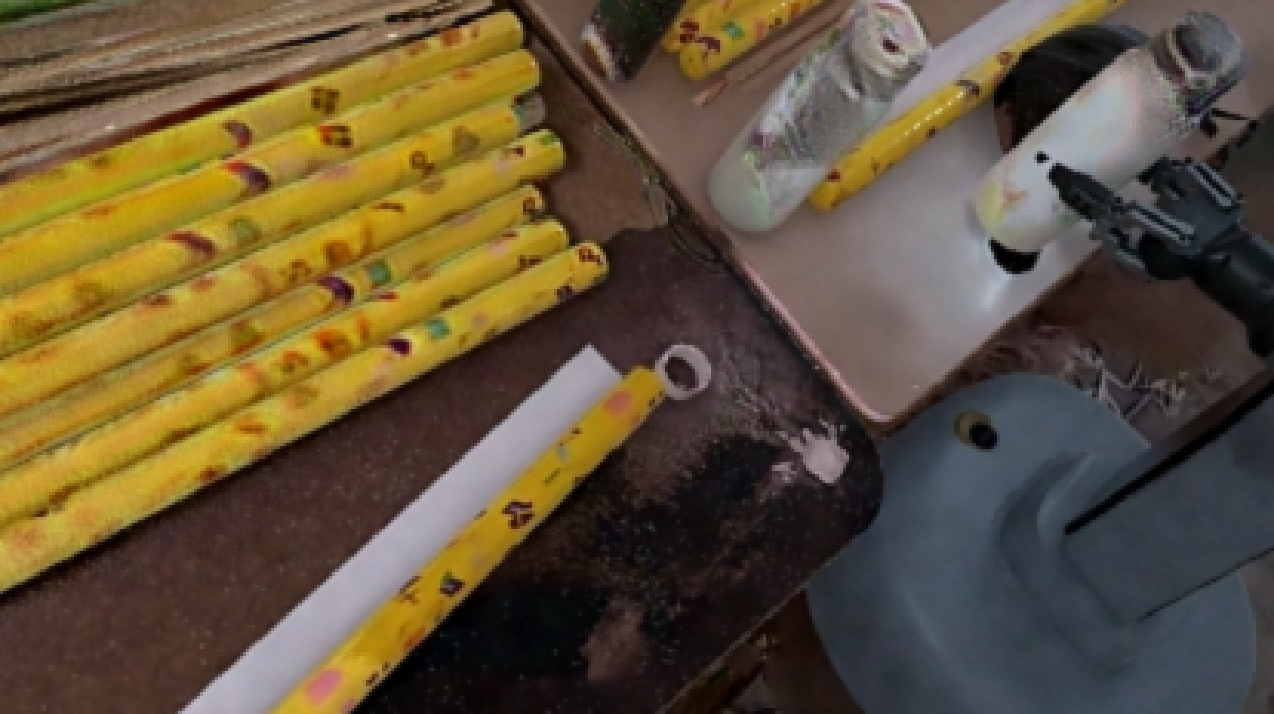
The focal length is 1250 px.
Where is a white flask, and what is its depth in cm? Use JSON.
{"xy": [1121, 140], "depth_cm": 82.1}
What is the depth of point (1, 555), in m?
0.64
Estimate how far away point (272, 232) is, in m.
0.75
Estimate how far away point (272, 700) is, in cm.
68.5
